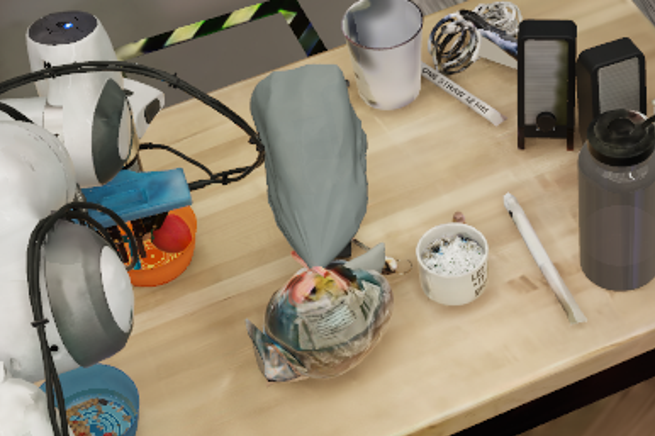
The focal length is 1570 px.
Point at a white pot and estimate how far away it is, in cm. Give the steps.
Position in the image: (467, 272)
Endpoints: (452, 222), (452, 304)
Size in pixels = 304 - 222 = 82 px
Real size ~ 9.4 cm
Distance from the camera = focal length * real size / size in pixels = 1570 * 9.4 / 82 = 180.0 cm
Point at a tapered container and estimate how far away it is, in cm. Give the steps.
Position in the image: (374, 31)
Endpoints: (349, 55), (420, 55)
Size in pixels = 420 - 349 = 71 px
Real size ~ 8.7 cm
Distance from the camera = focal length * real size / size in pixels = 1570 * 8.7 / 71 = 192.4 cm
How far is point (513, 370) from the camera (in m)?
1.694
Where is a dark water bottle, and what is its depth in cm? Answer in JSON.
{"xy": [620, 228], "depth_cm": 167.2}
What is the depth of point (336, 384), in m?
1.697
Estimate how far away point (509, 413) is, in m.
1.738
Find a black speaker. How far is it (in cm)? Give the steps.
Position in the image: (547, 114)
Endpoints: (517, 84), (575, 84)
Size in pixels = 575 - 517 = 58 px
Real size ~ 6.7 cm
Distance from the camera = focal length * real size / size in pixels = 1570 * 6.7 / 58 = 181.4 cm
